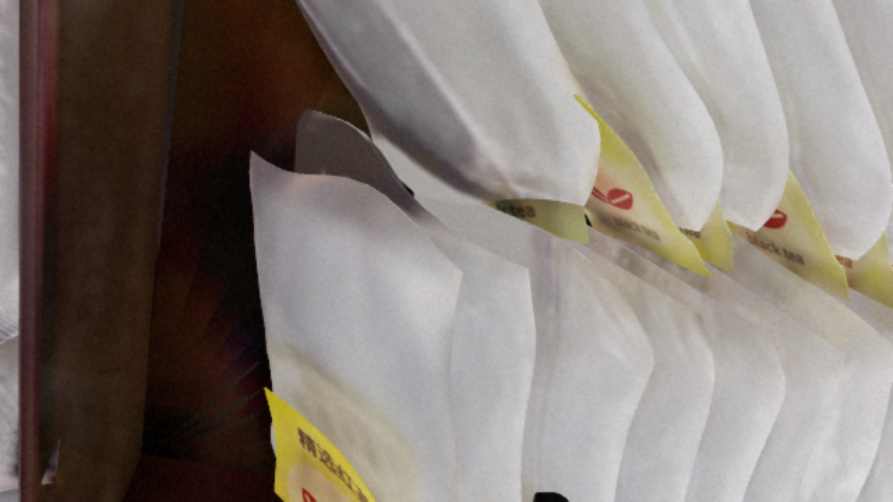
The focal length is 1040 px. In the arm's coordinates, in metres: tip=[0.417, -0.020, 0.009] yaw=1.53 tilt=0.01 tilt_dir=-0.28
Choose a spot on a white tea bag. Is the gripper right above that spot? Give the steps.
White tea bag: at (336, 423)
Going straight down, the gripper lands at: (425, 460)
Error right in the image ≈ -0.012 m
Error up in the image ≈ -0.004 m
Image right, in the arm's axes = (cos(yaw), sin(yaw)) = (cos(1.53), sin(1.53)) = (0.041, 0.999)
Image up, in the arm's axes = (-sin(yaw), cos(yaw)) = (-0.999, 0.041)
Move = error right × image right + error up × image up = -0.012 × (0.041, 0.999) + (-0.004) × (-0.999, 0.041) = (0.004, -0.012) m
New position = tip + move = (0.417, -0.020) + (0.004, -0.012) = (0.421, -0.032) m
Distance to move = √(0.004² + (-0.012)²) = 0.013 m
Lined up (within 0.02 m)? 0.013 < 0.02, so yes
